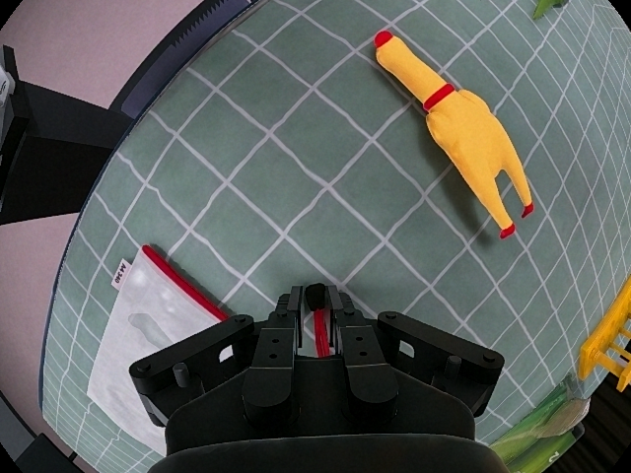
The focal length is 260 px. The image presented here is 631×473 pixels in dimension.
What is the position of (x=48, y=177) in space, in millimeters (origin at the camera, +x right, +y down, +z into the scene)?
(-351, -77, 205)

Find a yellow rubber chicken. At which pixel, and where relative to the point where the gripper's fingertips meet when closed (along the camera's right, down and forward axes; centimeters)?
[460, 140], offset (8.1, -9.4, -2.9)

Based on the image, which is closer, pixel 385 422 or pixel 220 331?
pixel 385 422

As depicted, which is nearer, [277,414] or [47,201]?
[277,414]

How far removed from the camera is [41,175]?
191 millimetres

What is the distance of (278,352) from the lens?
7.5 centimetres

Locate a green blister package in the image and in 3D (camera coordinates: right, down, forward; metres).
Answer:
[521, 444], at (0.254, 0.257, 0.171)

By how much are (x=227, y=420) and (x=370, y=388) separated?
0.121ft

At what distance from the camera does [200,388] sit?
7.1 centimetres

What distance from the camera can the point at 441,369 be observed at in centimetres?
7.7

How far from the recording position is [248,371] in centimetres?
6.1

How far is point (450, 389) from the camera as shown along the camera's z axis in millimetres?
66

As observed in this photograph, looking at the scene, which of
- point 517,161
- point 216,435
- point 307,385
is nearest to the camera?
point 216,435

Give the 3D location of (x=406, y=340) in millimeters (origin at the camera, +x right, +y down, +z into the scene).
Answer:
(36, 41, 92)

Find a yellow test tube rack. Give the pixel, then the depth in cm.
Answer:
(587, 347), 17.2 cm

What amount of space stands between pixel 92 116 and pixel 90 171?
0.101m

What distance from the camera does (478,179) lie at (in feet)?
0.406

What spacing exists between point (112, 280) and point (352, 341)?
17.7 centimetres

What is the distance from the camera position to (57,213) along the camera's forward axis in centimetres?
26.3

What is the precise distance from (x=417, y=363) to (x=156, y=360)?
0.096m
